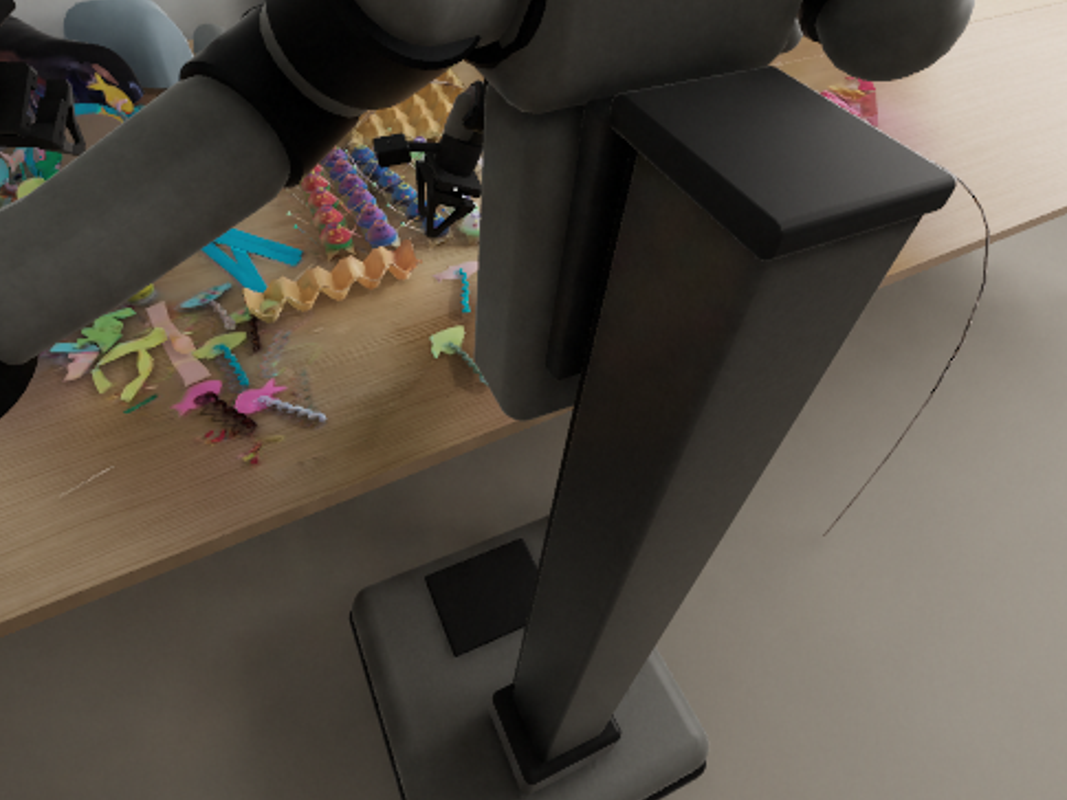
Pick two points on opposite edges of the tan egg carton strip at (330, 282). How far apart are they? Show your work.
True span ≈ 24.2 cm
Endpoints: (248, 308), (415, 256)
Span in the image = √((415 - 248)² + (308 - 256)²) = 175 px
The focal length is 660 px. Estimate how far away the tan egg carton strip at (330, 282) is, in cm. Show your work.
Depth = focal length · true span / span in the image = 660 · 24.2 / 175 = 91.3 cm
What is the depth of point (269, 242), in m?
1.015
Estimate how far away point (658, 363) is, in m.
0.378
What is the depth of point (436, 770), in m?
1.002
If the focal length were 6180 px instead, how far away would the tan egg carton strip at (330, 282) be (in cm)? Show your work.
Depth = focal length · true span / span in the image = 6180 · 24.2 / 175 = 854.6 cm
